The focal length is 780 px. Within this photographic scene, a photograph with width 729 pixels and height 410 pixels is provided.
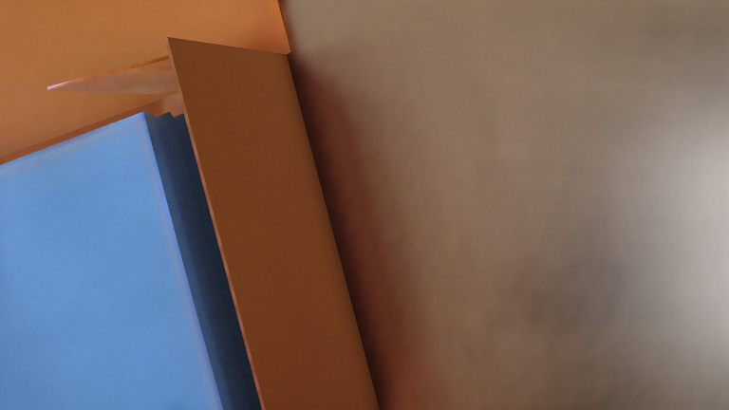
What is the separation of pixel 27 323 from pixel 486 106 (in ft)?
0.451

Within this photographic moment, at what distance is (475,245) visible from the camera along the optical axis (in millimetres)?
216

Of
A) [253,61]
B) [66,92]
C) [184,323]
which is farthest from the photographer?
[66,92]

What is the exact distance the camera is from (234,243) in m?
0.183

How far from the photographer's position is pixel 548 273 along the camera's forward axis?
20.9 centimetres

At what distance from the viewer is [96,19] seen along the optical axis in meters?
0.254

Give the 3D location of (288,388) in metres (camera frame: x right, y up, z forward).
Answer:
(-0.018, -0.044, 0.189)

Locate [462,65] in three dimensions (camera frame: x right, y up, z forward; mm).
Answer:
(27, 38, 212)

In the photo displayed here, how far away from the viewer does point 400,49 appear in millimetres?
218

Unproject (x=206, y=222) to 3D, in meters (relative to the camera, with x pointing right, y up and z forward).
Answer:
(-0.041, -0.005, 0.201)

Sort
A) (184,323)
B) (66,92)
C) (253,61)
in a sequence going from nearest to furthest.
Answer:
(184,323), (253,61), (66,92)

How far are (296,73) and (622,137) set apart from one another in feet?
0.308

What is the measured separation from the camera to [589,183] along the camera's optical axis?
202mm

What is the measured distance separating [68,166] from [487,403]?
129 millimetres

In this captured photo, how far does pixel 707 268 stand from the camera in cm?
19.4

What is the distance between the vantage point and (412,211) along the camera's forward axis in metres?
0.222

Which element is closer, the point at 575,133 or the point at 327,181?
the point at 575,133

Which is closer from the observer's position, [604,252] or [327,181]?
[604,252]

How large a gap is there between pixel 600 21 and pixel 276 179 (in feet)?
0.303

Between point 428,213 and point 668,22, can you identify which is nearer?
point 668,22

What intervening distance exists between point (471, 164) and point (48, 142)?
147 mm

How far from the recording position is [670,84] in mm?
193

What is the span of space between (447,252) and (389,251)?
0.017m
